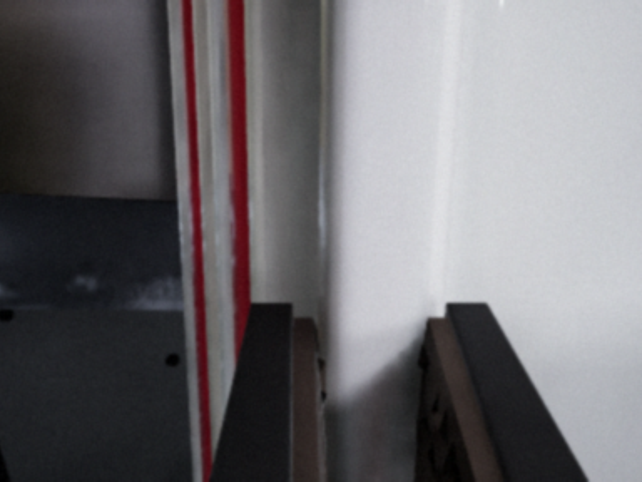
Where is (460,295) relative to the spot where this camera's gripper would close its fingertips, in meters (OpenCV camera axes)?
(0.012, -0.012, 0.014)

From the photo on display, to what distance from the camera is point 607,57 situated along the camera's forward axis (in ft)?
0.34

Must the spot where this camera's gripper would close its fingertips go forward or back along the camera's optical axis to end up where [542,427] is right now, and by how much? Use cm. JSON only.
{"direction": "back", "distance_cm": 2.4}

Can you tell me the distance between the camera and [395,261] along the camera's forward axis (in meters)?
0.08

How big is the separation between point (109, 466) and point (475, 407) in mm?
746

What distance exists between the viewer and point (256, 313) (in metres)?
0.09

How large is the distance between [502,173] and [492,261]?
0.01 m

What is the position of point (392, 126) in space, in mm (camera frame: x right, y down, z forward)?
(6, -10, 77)

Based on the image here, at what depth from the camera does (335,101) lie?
76mm

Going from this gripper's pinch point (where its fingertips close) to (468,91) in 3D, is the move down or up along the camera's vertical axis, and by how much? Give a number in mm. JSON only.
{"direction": "up", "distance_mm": 34}

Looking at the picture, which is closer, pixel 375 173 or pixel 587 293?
pixel 375 173

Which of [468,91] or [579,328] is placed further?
[579,328]

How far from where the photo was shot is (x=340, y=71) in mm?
75

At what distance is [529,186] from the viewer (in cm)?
10.7

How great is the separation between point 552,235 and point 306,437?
0.05 m

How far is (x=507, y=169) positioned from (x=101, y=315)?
649 millimetres

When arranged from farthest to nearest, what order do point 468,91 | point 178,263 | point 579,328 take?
point 178,263 > point 579,328 > point 468,91

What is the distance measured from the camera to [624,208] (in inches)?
4.44

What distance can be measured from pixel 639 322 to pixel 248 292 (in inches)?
2.01

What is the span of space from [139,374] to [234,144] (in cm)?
66.5

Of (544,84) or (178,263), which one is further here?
(178,263)

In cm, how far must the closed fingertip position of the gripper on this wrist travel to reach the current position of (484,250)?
2.6

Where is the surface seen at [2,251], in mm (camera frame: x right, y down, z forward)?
(-126, 4, 360)

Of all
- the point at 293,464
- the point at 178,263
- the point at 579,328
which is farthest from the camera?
the point at 178,263

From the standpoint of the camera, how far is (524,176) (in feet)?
0.35

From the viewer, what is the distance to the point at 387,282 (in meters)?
0.08

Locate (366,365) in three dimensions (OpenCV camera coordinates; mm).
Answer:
(4, 12, 85)
